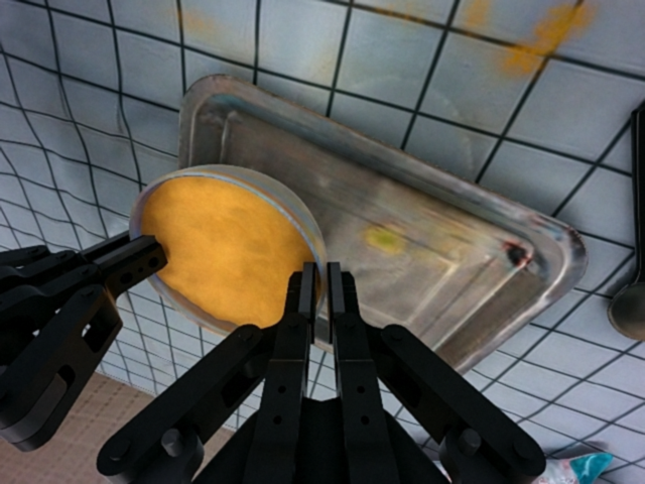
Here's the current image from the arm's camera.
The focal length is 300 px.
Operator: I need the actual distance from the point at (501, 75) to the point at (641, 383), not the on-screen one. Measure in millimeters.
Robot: 241 millimeters
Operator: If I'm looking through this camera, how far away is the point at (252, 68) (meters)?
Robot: 0.173 meters
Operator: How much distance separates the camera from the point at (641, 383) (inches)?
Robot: 8.4 inches
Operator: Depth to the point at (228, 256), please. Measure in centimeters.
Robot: 17.7 centimeters
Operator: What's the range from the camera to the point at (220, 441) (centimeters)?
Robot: 50.8 centimeters
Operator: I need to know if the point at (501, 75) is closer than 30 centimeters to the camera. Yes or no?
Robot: yes
